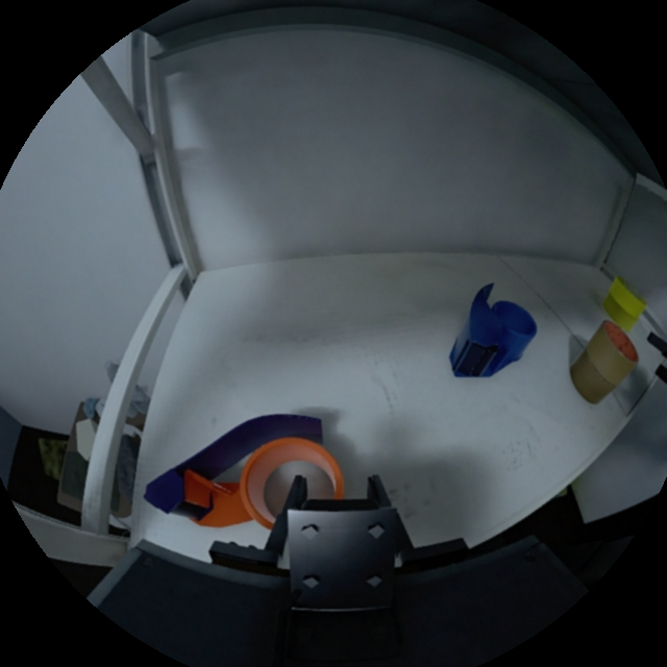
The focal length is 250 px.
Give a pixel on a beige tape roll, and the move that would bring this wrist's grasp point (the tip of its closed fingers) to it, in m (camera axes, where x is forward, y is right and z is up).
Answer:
[614,356], offset (0.037, 0.364, 0.066)

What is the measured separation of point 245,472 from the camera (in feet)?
0.503

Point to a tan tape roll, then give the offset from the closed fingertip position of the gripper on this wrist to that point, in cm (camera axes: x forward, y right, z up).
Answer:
(595,386), offset (6.8, 36.5, 2.2)

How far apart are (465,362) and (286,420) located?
202 millimetres

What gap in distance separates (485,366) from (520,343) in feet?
0.236

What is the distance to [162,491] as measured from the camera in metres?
0.127

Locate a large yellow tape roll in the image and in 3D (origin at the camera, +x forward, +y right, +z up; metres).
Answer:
(613, 293), at (0.351, 0.737, 0.106)

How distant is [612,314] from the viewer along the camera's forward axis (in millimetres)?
358

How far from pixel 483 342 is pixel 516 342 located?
0.271ft

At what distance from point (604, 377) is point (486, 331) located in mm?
218

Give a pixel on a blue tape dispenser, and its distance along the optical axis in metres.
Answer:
(491,344), 0.227 metres

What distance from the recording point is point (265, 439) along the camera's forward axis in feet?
0.671

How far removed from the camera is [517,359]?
282 millimetres

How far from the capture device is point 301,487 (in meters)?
0.126

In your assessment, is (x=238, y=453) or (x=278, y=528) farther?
(x=238, y=453)

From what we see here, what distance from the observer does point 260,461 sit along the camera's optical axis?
6.62 inches

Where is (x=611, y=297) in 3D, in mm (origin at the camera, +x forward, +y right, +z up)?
(361, 739, 96)

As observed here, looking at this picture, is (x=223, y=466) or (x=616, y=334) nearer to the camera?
(x=223, y=466)

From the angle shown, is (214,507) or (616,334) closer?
(214,507)

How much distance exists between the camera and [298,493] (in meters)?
0.119

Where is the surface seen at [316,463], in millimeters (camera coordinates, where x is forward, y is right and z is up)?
(199, -15, -114)
